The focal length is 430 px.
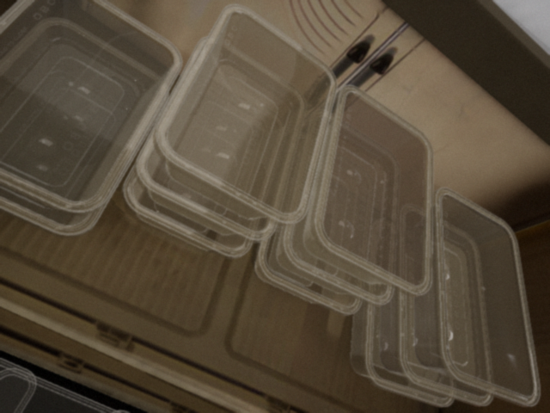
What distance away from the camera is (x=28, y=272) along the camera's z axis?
1.033 ft

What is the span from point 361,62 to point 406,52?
0.132ft

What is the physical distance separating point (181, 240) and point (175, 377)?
0.377 ft

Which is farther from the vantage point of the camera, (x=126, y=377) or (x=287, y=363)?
(x=126, y=377)

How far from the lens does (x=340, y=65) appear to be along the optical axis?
396mm

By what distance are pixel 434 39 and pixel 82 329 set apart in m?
0.356

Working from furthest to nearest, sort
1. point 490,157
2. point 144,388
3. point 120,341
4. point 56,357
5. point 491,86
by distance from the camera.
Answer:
1. point 144,388
2. point 56,357
3. point 490,157
4. point 491,86
5. point 120,341

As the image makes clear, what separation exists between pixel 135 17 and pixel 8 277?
26.8 cm

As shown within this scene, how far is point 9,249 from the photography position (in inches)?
12.38

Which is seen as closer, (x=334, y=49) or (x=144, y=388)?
(x=334, y=49)

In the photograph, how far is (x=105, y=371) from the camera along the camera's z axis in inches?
21.43

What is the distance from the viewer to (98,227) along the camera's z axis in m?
0.354

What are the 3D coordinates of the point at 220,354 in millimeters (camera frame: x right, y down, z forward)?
(-46, 125, 363)

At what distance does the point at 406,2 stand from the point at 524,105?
0.457 ft

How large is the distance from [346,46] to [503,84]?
136 millimetres

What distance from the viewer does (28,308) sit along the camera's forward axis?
12.09 inches

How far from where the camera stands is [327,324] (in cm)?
43.1

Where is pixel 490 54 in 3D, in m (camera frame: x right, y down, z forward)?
(0.173, -0.122, 0.343)

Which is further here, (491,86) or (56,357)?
(56,357)

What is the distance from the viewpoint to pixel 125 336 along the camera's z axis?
0.331 m

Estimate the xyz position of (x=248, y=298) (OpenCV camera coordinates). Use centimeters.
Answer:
(-2.4, 8.5, 39.8)

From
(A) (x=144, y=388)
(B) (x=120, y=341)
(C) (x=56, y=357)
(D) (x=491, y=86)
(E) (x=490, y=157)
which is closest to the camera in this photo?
(B) (x=120, y=341)

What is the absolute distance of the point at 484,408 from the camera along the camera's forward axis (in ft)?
1.379
